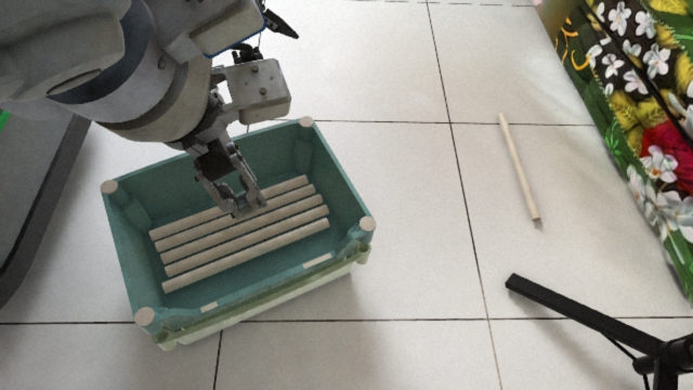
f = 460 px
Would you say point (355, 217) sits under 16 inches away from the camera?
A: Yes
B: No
B
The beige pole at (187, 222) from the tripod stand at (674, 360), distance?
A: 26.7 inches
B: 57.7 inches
A
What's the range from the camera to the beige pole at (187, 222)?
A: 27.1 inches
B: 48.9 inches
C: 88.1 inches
A
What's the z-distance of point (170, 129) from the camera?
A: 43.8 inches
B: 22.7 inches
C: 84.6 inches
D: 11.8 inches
D
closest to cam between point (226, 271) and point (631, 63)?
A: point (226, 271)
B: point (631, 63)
A
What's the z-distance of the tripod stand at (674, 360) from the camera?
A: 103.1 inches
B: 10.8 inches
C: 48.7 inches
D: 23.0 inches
D
